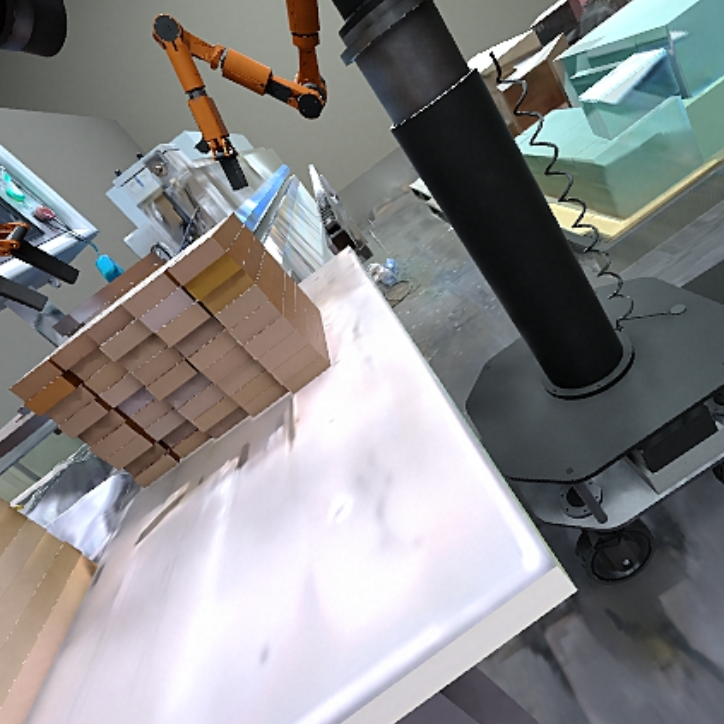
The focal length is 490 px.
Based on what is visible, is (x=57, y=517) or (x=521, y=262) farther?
(x=521, y=262)

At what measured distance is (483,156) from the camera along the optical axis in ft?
2.281

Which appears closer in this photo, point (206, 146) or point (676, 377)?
point (676, 377)

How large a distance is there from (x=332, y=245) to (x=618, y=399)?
607mm

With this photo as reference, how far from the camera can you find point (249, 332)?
444 millimetres

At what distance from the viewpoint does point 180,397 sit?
49.0 cm

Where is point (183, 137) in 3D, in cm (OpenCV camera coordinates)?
(-73.8, -95.0, 212.3)

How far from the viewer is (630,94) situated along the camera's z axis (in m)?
1.653

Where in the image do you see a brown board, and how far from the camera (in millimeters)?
[113,290], 705 millimeters

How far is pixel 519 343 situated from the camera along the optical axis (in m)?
1.156

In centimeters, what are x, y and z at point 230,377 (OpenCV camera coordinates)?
(-12.0, 1.3, 47.4)

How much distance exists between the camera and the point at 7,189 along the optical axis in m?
1.118

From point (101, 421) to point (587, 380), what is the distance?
0.770 m

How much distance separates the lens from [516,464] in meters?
0.885

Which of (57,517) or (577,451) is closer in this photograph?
(57,517)

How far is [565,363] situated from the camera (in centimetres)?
87.3

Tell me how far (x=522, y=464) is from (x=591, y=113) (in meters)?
1.552

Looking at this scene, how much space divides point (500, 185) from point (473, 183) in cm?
4.2
